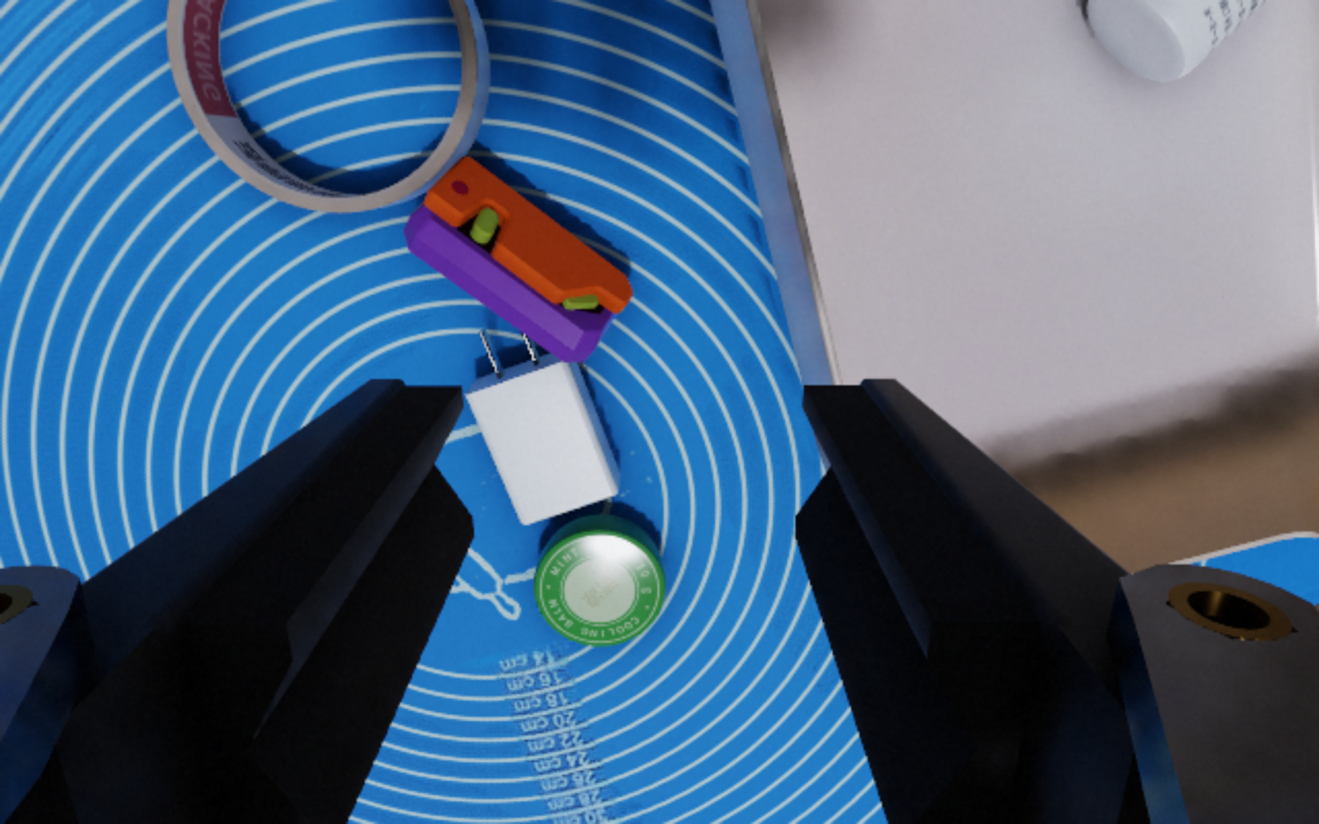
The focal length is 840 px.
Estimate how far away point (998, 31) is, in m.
0.254
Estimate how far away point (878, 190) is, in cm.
26.7
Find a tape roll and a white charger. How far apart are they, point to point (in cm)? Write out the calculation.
Tape roll: at (248, 163), depth ≈ 24.2 cm
White charger: at (569, 470), depth ≈ 27.1 cm
Offset across the image ≈ 12.8 cm
Depth offset = 27.1 - 24.2 = 2.9 cm
Total distance = √(offset across the image² + depth offset²) = √(12.8² + 2.9²) = 13.1 cm
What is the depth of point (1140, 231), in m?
0.273
